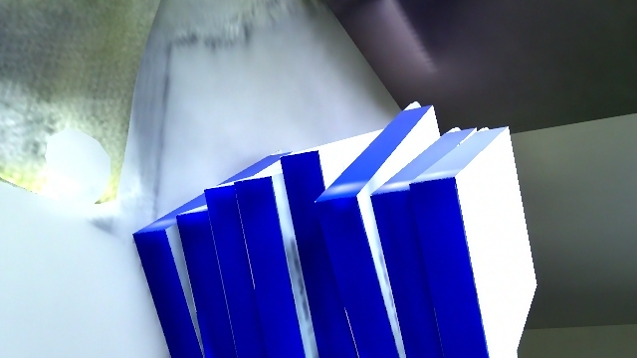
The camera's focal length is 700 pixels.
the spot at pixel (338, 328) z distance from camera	12.5 inches
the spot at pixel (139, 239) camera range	13.3 inches
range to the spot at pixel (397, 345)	12.1 inches
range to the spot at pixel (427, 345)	12.1 inches
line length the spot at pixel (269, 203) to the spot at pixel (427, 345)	3.7 inches
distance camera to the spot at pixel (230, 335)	13.2 inches
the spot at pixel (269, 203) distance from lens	12.2 inches
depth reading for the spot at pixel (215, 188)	12.8 inches
